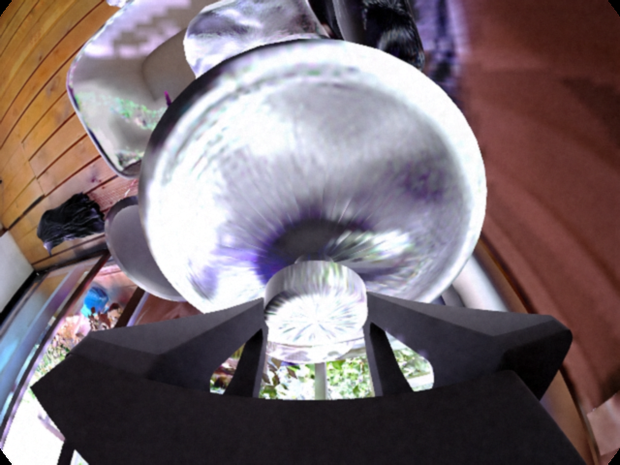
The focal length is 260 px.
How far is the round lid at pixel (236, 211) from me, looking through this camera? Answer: Depth: 10.1 cm.
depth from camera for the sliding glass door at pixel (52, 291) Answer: Estimated at 77.2 cm.
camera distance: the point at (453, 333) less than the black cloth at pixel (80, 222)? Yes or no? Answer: yes
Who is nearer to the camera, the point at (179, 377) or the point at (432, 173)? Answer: Looks like the point at (179, 377).
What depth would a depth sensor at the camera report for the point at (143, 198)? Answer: Looks like 10.8 cm.
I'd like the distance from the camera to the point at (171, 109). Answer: Looks like 8.6 cm.
